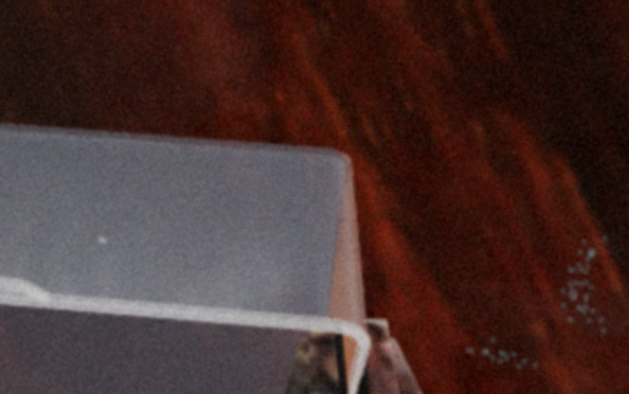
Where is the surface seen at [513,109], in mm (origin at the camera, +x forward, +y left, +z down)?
(230, -67, -29)

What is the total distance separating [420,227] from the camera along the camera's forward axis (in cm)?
22.3

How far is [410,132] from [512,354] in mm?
80

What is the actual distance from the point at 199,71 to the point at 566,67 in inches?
4.89

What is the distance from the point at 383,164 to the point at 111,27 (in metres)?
0.10

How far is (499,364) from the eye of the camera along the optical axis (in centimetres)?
21.6

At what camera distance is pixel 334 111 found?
230 mm

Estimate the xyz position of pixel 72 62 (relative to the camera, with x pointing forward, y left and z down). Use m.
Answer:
(0.233, 0.083, -0.046)

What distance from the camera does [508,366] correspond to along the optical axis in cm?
21.6

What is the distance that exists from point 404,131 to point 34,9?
0.14m

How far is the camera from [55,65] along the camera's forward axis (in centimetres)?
23.3

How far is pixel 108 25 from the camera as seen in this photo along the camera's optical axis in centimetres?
23.5

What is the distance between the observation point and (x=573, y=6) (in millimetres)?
235

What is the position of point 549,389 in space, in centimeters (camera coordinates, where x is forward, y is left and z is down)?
(21.5, -7.5, 6.2)

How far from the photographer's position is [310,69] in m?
0.23

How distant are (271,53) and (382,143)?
4.9 centimetres

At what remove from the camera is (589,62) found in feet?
0.76

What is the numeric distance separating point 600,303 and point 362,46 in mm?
115
